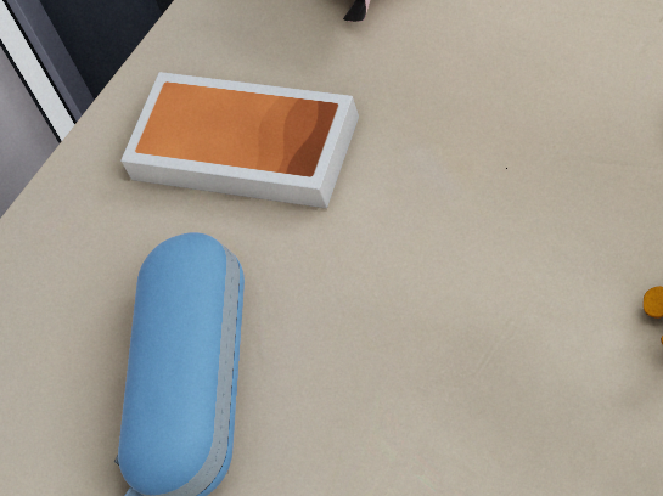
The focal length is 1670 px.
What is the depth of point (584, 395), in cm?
116.2
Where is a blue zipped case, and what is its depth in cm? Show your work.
Location: (186, 294)
Endpoints: (126, 371), (237, 383)
Size in the image = √((237 − 126)² + (383 − 371)²) = 112 px
Physical size ≈ 7.8 cm
Depth = focal length × physical size / size in the image = 1670 × 7.8 / 112 = 116.3 cm
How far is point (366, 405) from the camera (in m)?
1.186
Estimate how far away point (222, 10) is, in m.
1.417
